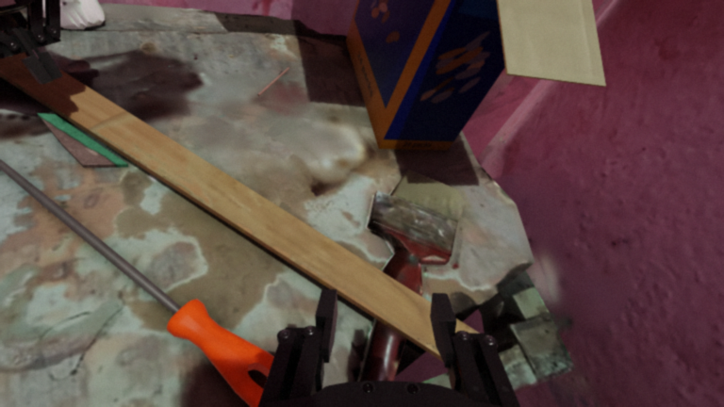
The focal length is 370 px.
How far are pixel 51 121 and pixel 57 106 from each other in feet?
0.045

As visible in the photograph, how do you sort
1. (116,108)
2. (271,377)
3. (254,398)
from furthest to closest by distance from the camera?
(116,108)
(254,398)
(271,377)

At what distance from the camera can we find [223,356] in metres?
0.243

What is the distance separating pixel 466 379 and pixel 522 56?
0.212 metres

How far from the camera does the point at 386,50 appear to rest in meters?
0.416

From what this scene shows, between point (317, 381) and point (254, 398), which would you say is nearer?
point (317, 381)

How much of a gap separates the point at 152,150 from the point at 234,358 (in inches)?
7.79

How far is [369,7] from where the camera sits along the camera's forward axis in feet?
1.522

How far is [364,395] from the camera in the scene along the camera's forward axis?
0.400ft

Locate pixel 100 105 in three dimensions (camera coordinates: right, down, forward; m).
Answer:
(-0.240, -0.091, 0.339)

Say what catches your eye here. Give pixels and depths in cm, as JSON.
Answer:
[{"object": "red handled paint brush", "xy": [423, 240], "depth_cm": 35.7}, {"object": "long wooden batten", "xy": [270, 230], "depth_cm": 31.0}]

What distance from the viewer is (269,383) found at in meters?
0.131

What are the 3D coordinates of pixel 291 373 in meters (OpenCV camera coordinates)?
(-0.029, 0.071, 0.153)

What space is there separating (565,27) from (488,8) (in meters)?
0.070

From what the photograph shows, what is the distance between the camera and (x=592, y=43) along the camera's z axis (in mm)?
281

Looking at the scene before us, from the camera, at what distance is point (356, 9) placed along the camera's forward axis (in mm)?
506

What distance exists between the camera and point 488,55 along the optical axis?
0.358 m

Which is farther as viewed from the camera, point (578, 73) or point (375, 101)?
point (375, 101)
